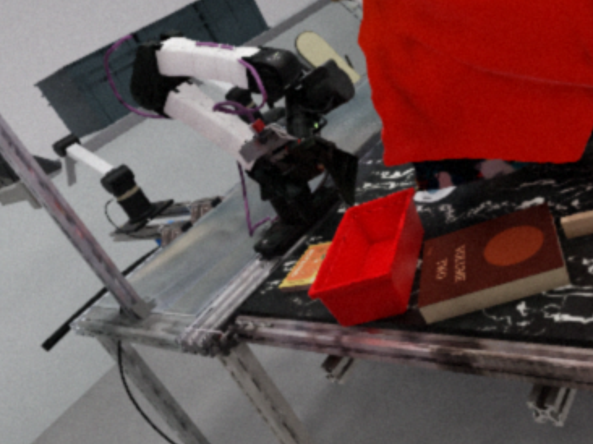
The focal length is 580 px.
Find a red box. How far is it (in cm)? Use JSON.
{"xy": [366, 290], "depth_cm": 70.6}
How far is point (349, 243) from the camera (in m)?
0.846
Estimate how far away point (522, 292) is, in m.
0.635
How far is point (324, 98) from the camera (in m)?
0.919
